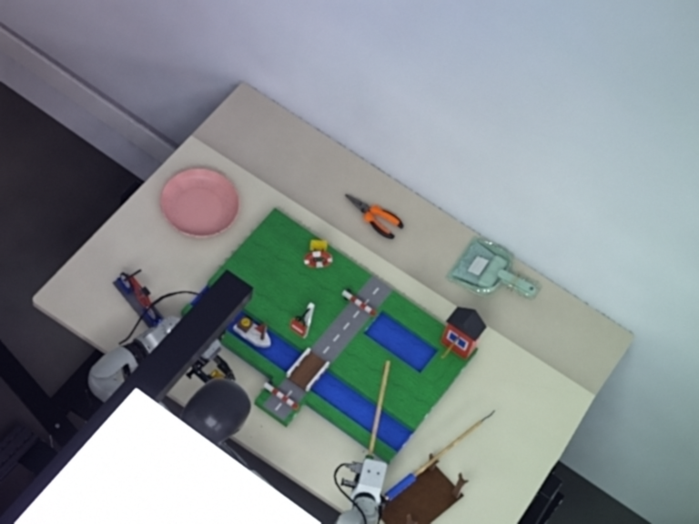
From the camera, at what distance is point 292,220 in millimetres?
4434

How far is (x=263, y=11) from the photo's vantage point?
4384 millimetres

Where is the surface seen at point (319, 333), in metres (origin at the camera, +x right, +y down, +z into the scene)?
(-0.068, 0.165, 4.296)

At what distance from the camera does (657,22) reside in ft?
11.862

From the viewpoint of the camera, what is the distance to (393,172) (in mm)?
4557

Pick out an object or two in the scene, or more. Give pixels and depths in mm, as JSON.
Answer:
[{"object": "bicycle", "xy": [126, 282], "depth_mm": 4290}, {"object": "light green dustpan", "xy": [476, 263], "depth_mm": 4444}, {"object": "yacht", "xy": [257, 339], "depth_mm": 4269}, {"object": "rod", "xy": [370, 454], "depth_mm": 4005}, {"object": "boat hook", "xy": [405, 481], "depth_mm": 4106}, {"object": "pink plate", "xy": [188, 201], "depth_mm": 4448}]

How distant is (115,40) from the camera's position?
490.4 centimetres

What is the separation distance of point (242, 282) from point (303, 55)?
131.7cm

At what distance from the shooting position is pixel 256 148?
14.940 ft

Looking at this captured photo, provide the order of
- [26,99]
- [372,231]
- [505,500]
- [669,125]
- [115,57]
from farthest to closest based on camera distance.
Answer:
[26,99]
[115,57]
[372,231]
[505,500]
[669,125]

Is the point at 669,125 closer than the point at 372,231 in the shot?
Yes

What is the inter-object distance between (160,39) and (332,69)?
23.20 inches

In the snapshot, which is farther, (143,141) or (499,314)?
(143,141)

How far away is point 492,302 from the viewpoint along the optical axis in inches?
174.39

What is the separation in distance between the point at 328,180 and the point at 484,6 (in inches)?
31.52

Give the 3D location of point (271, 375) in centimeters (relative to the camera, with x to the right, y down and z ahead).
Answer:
(-17.7, 25.8, 422.7)

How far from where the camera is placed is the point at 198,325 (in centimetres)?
315.8

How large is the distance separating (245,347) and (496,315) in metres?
0.613
